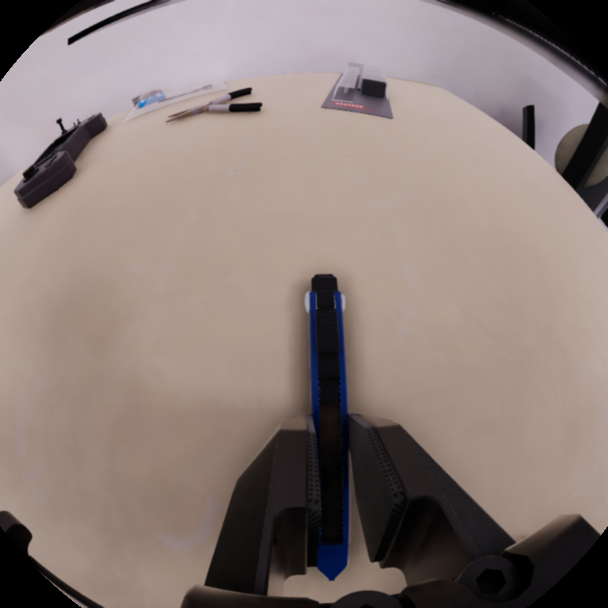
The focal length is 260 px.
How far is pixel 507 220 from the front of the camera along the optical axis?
0.15m

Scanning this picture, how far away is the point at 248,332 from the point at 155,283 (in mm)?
60

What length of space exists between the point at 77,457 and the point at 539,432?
0.22 meters

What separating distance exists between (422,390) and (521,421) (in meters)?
0.06

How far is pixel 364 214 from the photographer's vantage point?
144 millimetres

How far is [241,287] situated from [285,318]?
27mm

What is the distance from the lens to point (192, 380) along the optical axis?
9.6cm

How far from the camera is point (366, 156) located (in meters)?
0.18

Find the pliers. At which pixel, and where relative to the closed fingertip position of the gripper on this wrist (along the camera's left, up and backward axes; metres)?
[215,102], offset (0.123, 0.302, -0.164)

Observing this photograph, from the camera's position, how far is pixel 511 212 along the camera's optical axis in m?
0.16

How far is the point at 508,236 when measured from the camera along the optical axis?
143 millimetres

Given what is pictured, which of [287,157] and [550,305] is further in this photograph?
[287,157]

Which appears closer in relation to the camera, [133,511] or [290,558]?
[290,558]

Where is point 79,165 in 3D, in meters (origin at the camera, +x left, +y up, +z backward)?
(0.290, 0.178, -0.211)

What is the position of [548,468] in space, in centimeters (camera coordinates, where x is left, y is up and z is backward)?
(-12.3, -8.3, -6.9)

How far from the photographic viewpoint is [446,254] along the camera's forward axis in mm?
131

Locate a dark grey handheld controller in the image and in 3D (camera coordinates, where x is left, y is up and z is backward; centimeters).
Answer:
[52, 177], at (28.8, 14.5, -17.1)

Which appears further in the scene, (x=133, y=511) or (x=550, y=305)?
(x=550, y=305)

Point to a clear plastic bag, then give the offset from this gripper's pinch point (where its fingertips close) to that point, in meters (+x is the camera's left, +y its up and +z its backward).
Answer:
(155, 102), offset (0.250, 0.368, -0.195)

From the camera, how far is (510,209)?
0.528ft
